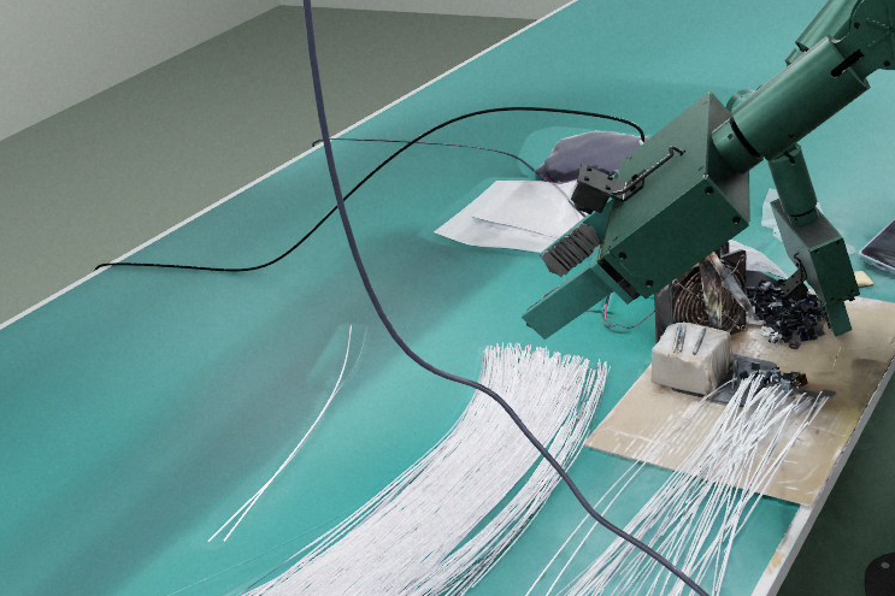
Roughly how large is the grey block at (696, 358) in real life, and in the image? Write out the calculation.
Actual size ≈ 10.9 cm
Edge pixels: (651, 349), (732, 366)
Apparent size = √((732 - 651)² + (366 - 349)²) = 83 px
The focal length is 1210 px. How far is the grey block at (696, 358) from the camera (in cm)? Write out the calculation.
Depth = focal length × actual size / apparent size = 1210 × 10.9 / 83 = 158.9 cm
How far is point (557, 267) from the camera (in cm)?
93.0
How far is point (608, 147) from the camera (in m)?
2.124
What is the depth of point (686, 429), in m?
1.436
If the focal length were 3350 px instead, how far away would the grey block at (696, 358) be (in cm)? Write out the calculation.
Depth = focal length × actual size / apparent size = 3350 × 10.9 / 83 = 439.9 cm
